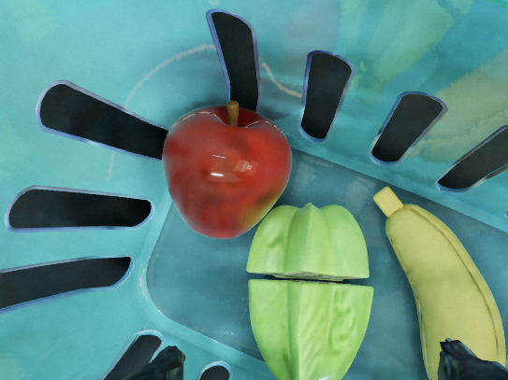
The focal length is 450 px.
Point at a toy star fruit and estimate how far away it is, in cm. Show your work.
Location: (283, 232)
Edges: (253, 238), (365, 244)
Apparent span = sqrt((365 - 253)**2 + (244 - 238)**2) = 112 px
True span ~ 4.6 cm
Depth = focal length * true span / apparent span = 450 * 4.6 / 112 = 18.5 cm
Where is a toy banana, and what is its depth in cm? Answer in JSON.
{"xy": [449, 278], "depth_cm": 18.0}
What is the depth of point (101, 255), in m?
0.186
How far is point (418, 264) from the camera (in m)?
0.185
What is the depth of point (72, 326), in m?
0.175
